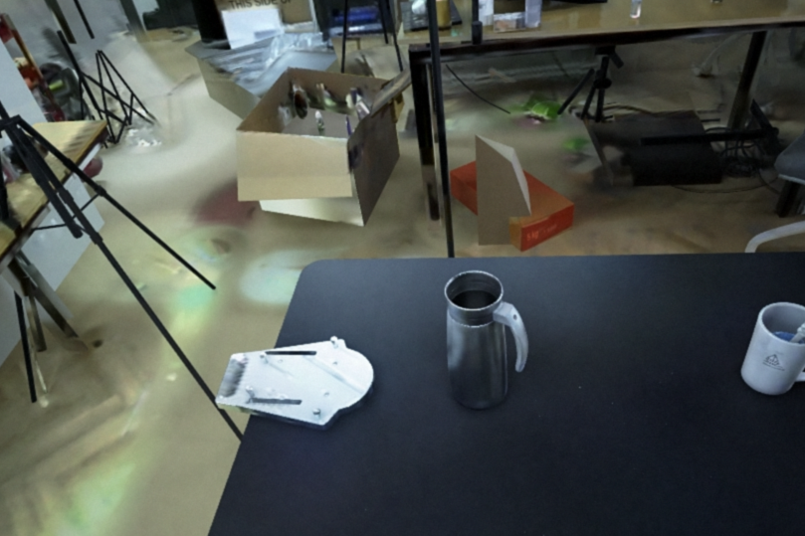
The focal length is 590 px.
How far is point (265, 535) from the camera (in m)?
0.87
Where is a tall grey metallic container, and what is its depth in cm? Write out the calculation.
Pixel: (483, 355)
Edge pixels: (446, 341), (527, 338)
Span in the image = √((527 - 446)² + (341 - 338)²) = 81 px
True span ≈ 12.2 cm
Depth = focal length · true span / span in the image = 590 · 12.2 / 81 = 88.9 cm
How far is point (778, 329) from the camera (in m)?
0.92
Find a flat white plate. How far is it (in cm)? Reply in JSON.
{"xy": [291, 385], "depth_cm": 104.5}
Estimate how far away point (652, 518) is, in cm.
80.9
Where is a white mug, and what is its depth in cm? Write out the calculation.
Pixel: (760, 366)
Edge pixels: (773, 303), (798, 381)
Span in the image = √((798 - 773)² + (381 - 303)²) = 82 px
True span ≈ 12.8 cm
Depth = focal length · true span / span in the image = 590 · 12.8 / 82 = 92.1 cm
